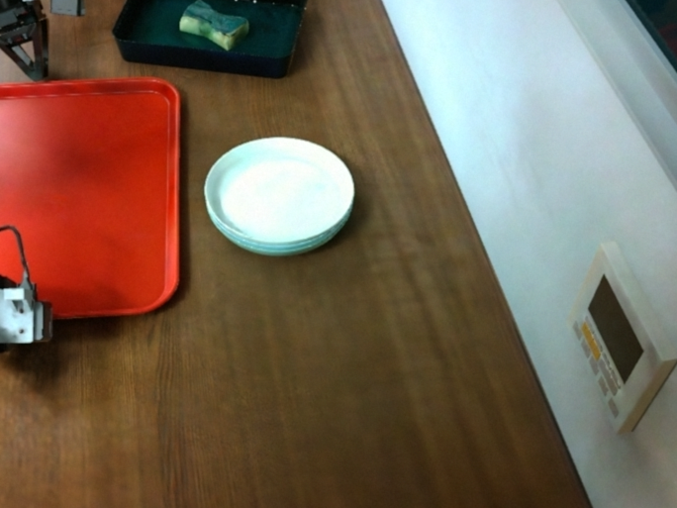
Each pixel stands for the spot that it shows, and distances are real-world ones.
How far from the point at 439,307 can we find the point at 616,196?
1.052 feet

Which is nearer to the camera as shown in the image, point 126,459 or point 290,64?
point 126,459

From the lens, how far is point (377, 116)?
1.232 m

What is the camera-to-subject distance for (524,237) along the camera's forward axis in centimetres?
96.2

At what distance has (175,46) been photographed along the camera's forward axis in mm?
1238

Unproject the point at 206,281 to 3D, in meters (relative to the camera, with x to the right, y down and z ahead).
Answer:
(-0.157, 0.033, 1.037)

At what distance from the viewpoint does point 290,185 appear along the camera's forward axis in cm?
111.7

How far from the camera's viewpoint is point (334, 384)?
0.957 meters

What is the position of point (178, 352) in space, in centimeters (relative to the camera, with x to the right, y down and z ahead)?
(-17.9, 10.9, 97.3)

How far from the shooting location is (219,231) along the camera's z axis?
108.7cm

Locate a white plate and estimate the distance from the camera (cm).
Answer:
(309, 187), 111.6 cm

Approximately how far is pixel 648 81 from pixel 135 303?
59.6 cm

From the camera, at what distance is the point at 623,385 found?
0.751 metres

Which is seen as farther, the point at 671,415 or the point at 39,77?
the point at 39,77

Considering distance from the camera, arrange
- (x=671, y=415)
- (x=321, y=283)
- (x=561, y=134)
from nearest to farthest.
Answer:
1. (x=671, y=415)
2. (x=561, y=134)
3. (x=321, y=283)

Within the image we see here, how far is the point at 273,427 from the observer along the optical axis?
3.021ft

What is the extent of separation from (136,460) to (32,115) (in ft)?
1.817

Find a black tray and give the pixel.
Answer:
(145, 13)

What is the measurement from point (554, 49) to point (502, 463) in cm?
41.4
